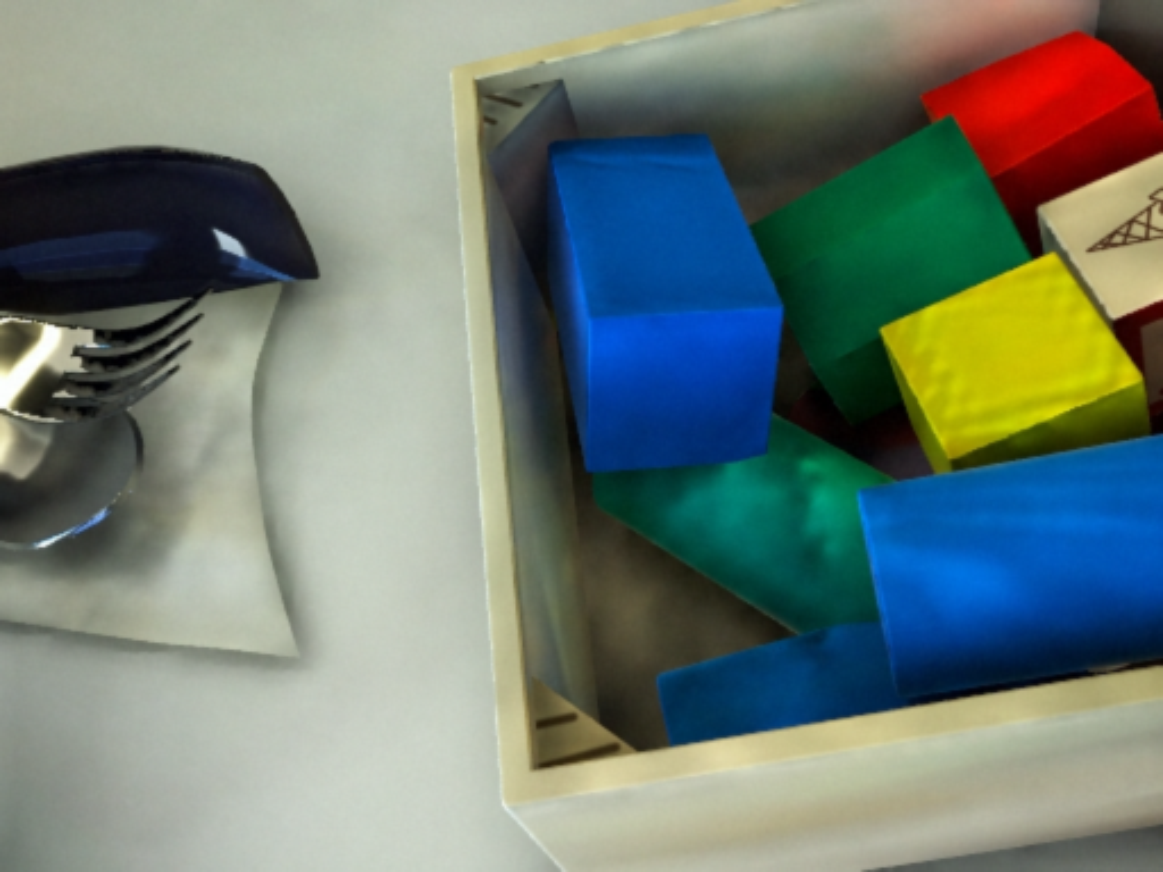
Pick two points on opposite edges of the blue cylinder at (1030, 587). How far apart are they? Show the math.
Physical size ≈ 2.9 cm
Edge pixels: (1008, 461), (1046, 676)
Apparent size = √((1046 − 1008)² + (676 − 461)²) = 218 px
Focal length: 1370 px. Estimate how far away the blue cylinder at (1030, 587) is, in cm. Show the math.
Depth = focal length × physical size / apparent size = 1370 × 2.9 / 218 = 18.2 cm
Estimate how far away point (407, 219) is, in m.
0.304
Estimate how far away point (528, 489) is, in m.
0.207
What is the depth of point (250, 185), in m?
0.274
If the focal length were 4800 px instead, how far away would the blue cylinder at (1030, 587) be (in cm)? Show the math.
Depth = focal length × physical size / apparent size = 4800 × 2.9 / 218 = 63.9 cm
